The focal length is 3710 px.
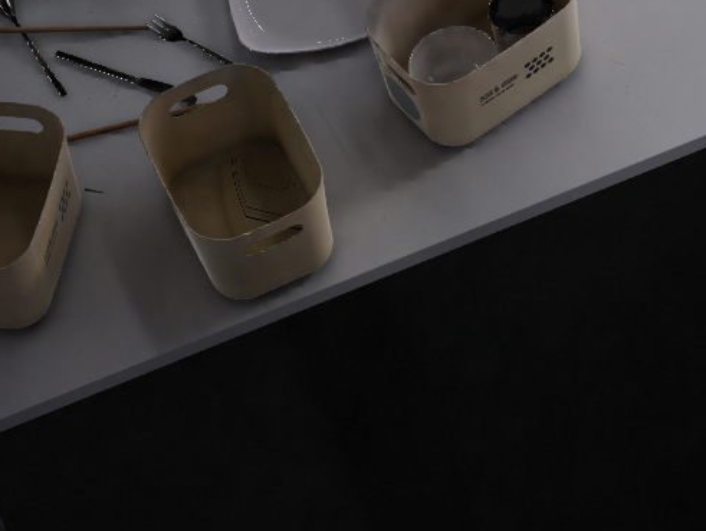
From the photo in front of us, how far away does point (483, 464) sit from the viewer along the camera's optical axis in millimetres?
5174

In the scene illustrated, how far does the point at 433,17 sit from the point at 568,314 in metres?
0.812

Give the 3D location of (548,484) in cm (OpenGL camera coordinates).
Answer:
(27.1, -30.3, -513.9)

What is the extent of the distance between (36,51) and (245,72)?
361mm

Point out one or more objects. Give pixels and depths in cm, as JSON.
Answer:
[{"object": "metal knife", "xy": [92, 66], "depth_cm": 470.9}, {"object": "cream bin", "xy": [249, 246], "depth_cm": 451.1}, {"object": "wooden chopstick", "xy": [35, 30], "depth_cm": 474.5}]

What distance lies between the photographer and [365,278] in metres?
4.477

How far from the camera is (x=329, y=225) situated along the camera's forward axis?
4464mm

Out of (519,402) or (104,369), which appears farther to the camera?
(519,402)

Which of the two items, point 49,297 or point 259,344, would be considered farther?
point 259,344

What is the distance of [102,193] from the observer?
4.598m

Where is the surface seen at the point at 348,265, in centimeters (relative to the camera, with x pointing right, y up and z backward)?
(-0.5, 0.0, -447.7)

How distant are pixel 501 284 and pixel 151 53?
2.754 feet

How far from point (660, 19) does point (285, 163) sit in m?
0.503

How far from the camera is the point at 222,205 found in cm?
455.4

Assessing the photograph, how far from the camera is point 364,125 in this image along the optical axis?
4.594m

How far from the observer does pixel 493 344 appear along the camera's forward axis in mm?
5285

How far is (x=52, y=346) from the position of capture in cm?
447.7

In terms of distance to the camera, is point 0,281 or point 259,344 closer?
point 0,281
